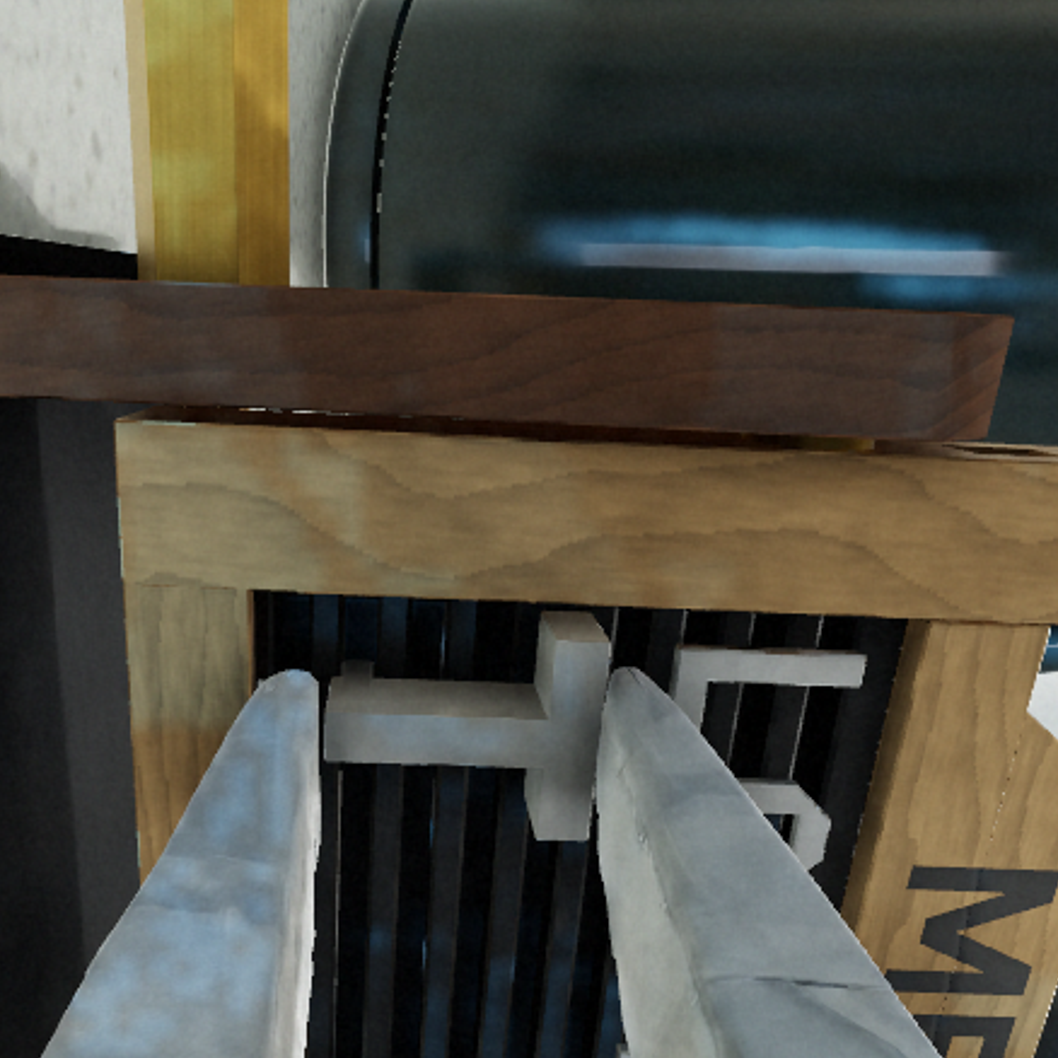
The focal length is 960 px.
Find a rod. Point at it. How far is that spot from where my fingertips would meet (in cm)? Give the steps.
Where the fingertips would meet: pixel (456, 725), depth ≈ 11.0 cm
Rod: pixel (225, 90), depth ≈ 10.1 cm
Forward = object depth - fingertip depth = 10.1 - 11.0 = -0.9 cm
Right of the fingertips ≈ -2.5 cm
Down from the fingertips ≈ -6.7 cm
Straight-line distance = √(forward² + right² + down²) = √((-0.9)² + (-2.5)² + (-6.7)²) = 7.2 cm
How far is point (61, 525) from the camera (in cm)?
13.1
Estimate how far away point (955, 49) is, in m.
0.204
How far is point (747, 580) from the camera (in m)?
0.106
